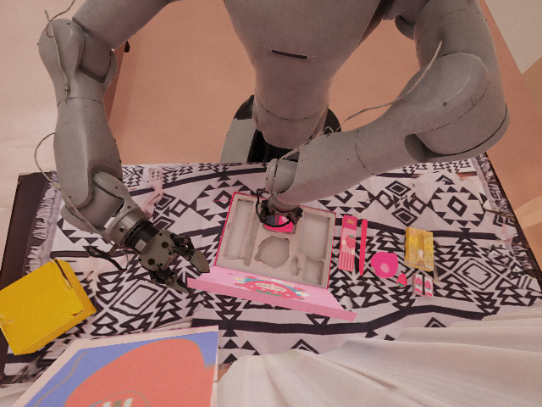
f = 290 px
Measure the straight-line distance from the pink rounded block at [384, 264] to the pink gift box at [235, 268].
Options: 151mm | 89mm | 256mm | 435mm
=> 435mm
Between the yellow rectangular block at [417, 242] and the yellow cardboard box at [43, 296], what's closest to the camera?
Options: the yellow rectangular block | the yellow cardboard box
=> the yellow cardboard box
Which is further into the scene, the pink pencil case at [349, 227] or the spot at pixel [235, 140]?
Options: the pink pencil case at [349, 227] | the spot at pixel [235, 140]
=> the spot at pixel [235, 140]
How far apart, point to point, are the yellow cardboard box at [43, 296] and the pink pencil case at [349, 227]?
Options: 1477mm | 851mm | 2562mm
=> 851mm
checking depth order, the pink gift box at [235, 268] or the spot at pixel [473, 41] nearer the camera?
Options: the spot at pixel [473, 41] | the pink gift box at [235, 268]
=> the spot at pixel [473, 41]
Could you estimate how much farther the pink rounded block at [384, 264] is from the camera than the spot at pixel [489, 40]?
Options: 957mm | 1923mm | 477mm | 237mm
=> 477mm
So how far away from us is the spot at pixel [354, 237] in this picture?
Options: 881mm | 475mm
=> 881mm
